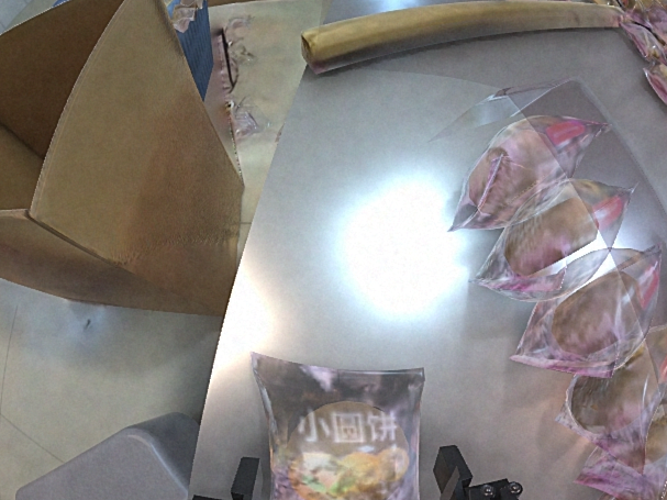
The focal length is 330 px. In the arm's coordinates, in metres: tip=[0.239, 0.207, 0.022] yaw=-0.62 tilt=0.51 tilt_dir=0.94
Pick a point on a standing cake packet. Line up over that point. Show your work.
Standing cake packet: pixel (503, 186)
Where the gripper would land: (345, 454)
Offset right in the picture: about 0.062 m
Offset up in the picture: about 0.111 m
Picture right, in the arm's axes = (cos(yaw), sin(yaw)) = (cos(-0.62), sin(-0.62)) = (0.814, -0.581)
Picture up, in the arm's axes = (-sin(yaw), cos(yaw)) = (0.581, 0.814)
Move = offset right * picture right + offset up * picture up = 0.062 * (0.814, -0.581) + 0.111 * (0.581, 0.814) = (0.115, 0.054) m
Goal = tip + move = (0.239, 0.207) + (0.115, 0.054) = (0.354, 0.261) m
Distance to move = sqrt(0.115^2 + 0.054^2) = 0.127 m
Lined up already (within 0.02 m)? 0.127 >= 0.02, so no
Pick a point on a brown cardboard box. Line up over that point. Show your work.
Brown cardboard box: pixel (86, 86)
Where the gripper would land: (345, 454)
Offset right in the picture: about -0.227 m
Offset up in the picture: about 0.257 m
Picture right, in the arm's axes = (cos(yaw), sin(yaw)) = (cos(-0.62), sin(-0.62)) = (0.814, -0.581)
Picture up, in the arm's axes = (-sin(yaw), cos(yaw)) = (0.581, 0.814)
Move = offset right * picture right + offset up * picture up = -0.227 * (0.814, -0.581) + 0.257 * (0.581, 0.814) = (-0.035, 0.341) m
Goal = tip + move = (0.239, 0.207) + (-0.035, 0.341) = (0.204, 0.548) m
Distance to move = sqrt((-0.035)^2 + 0.341^2) = 0.343 m
Lined up already (within 0.02 m)? 0.343 >= 0.02, so no
